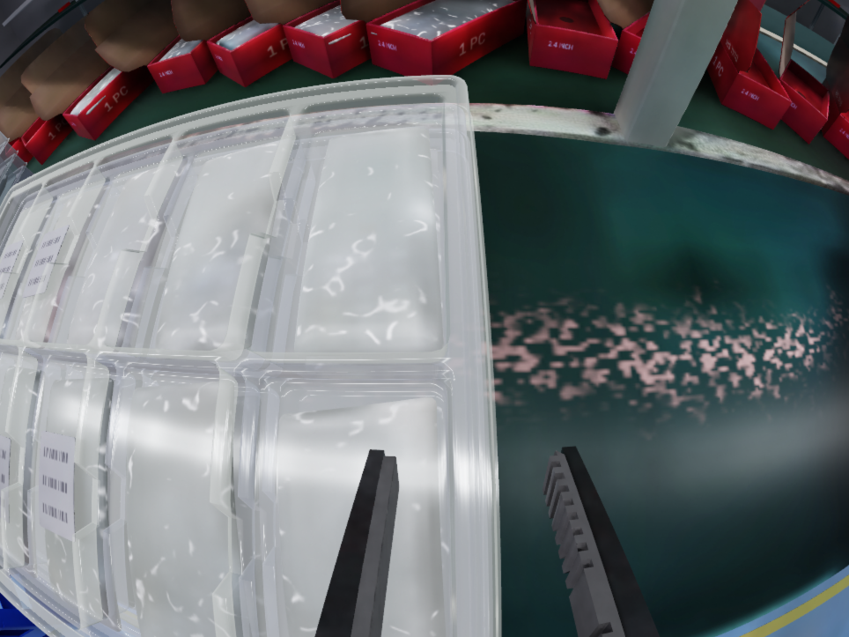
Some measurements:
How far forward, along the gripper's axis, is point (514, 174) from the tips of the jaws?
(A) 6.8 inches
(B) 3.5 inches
A

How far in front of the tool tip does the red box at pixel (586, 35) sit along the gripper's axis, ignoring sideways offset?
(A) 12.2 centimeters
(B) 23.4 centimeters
B

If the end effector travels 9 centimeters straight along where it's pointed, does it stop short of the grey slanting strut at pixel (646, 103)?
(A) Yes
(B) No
A

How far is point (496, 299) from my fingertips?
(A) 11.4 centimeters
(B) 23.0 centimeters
A

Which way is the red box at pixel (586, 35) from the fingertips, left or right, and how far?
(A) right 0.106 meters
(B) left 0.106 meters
A

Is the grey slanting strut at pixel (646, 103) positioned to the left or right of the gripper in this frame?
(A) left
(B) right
B

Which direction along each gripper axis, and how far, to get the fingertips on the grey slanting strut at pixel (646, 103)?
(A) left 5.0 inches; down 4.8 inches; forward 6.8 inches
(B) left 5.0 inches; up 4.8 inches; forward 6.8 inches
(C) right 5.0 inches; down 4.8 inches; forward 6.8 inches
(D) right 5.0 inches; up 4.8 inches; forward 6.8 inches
D

